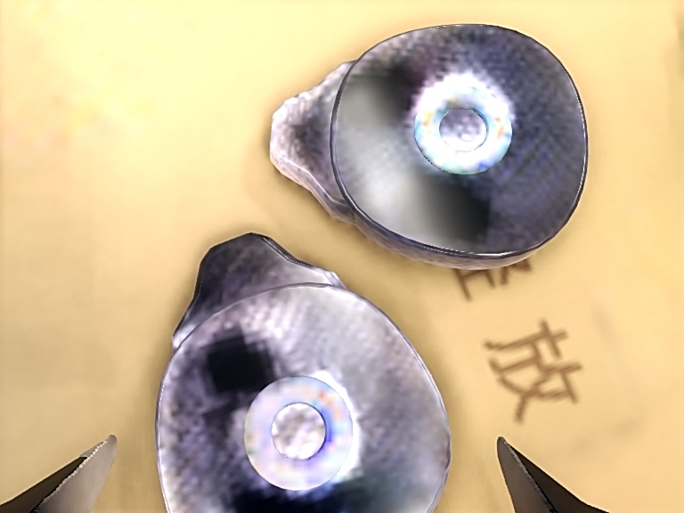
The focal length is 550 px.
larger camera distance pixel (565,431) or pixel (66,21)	Pixel (66,21)
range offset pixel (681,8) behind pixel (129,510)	0.034 m
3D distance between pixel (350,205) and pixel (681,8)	0.128 m
